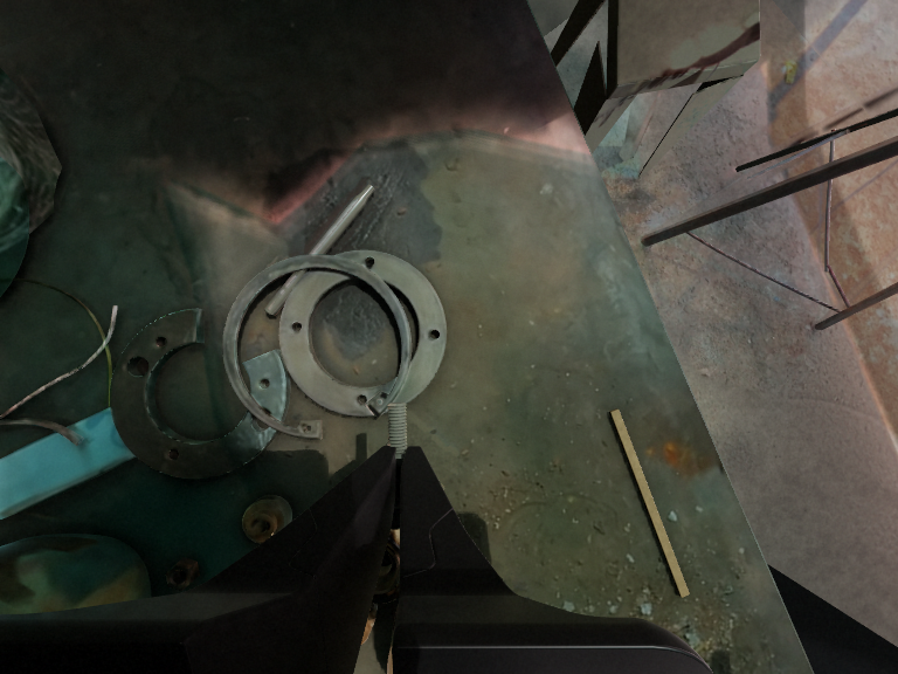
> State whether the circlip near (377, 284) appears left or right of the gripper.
left
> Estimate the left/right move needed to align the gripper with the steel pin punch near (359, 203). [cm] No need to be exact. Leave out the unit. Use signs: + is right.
-3
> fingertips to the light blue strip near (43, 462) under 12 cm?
No.
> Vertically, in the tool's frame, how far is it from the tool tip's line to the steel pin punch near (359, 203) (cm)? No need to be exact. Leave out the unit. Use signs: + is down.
-8
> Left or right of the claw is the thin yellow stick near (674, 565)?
right
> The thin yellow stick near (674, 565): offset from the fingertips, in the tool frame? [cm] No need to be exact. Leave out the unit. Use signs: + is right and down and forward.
13, 9, 5
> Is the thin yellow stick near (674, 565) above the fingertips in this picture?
No.
